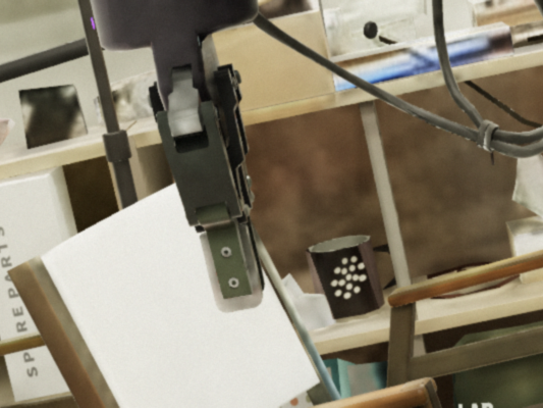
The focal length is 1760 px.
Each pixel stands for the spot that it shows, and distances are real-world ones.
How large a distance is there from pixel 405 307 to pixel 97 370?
486 millimetres

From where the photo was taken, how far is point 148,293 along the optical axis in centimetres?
201.8

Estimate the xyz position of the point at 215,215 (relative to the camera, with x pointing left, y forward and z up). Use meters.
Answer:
(0.025, 0.775, -0.005)

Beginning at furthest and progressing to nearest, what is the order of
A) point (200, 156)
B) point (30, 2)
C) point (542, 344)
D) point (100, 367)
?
1. point (30, 2)
2. point (542, 344)
3. point (100, 367)
4. point (200, 156)

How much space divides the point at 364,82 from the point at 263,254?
130.1 centimetres

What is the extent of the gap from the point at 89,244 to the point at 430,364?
0.48 m

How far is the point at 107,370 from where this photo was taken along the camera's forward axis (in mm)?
1857

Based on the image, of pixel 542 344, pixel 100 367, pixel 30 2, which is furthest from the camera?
pixel 30 2

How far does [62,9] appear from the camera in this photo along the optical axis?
8.954 ft

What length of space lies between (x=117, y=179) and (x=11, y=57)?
62.5 centimetres

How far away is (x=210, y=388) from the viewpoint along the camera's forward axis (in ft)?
6.68

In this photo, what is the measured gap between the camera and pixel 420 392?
5.269 feet

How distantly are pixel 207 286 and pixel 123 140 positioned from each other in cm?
21.8

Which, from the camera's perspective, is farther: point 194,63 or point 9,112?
point 9,112

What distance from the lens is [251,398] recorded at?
82.36 inches

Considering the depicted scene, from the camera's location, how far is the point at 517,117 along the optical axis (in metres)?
2.43

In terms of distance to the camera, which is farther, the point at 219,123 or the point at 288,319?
the point at 288,319

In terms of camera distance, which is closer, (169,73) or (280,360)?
(169,73)

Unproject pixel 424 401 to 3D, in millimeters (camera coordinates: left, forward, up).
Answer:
(-140, 1607, -180)

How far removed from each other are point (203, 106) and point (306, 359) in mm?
1467

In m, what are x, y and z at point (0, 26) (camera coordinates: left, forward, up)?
(0.422, 2.737, 0.277)

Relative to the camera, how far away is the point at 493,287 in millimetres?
2474

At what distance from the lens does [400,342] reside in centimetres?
218.1
